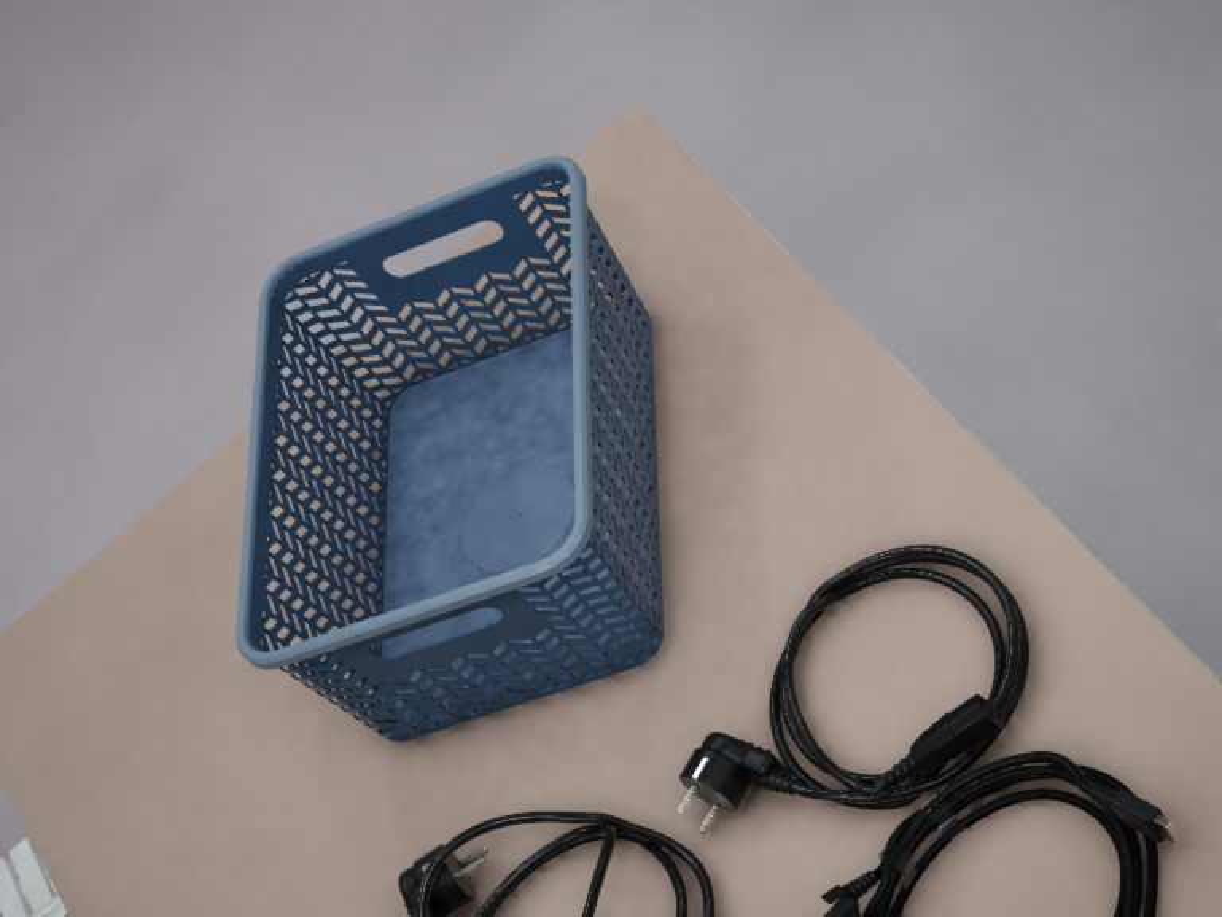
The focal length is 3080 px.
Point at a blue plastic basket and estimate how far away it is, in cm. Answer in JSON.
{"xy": [473, 565], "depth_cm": 184.9}
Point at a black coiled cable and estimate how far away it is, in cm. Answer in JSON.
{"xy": [976, 720], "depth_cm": 156.0}
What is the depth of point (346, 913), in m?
1.747
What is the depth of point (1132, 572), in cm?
276.1
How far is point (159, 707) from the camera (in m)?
1.917
